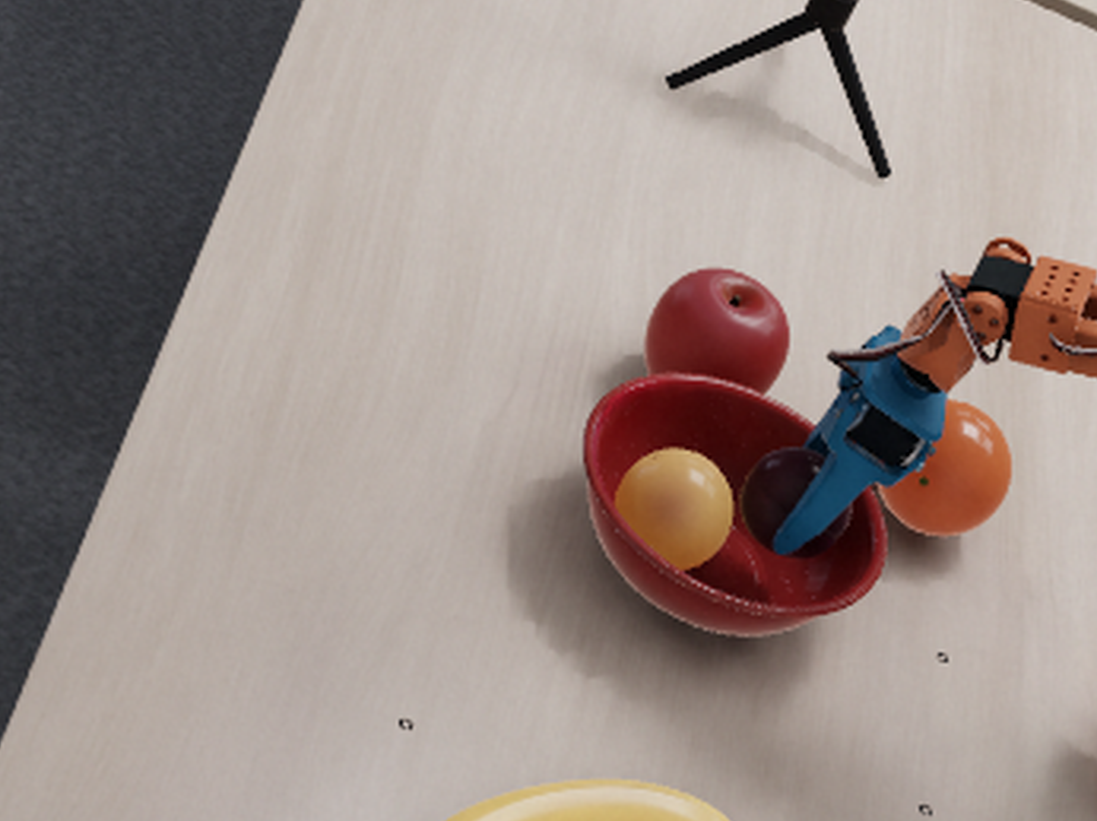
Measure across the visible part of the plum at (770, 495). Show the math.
Real size ≈ 4.8 cm
Opposite edges: (751, 532), (797, 447)
Apparent size = sqrt((797 - 751)^2 + (532 - 447)^2) = 97 px
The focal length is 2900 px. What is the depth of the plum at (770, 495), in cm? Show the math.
Distance from the camera = focal length * real size / apparent size = 2900 * 4.8 / 97 = 143.5 cm
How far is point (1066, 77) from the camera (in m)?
1.990
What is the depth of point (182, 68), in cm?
284.8
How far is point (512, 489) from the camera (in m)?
1.453
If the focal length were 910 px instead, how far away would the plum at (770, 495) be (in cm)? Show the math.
Distance from the camera = focal length * real size / apparent size = 910 * 4.8 / 97 = 45.0 cm
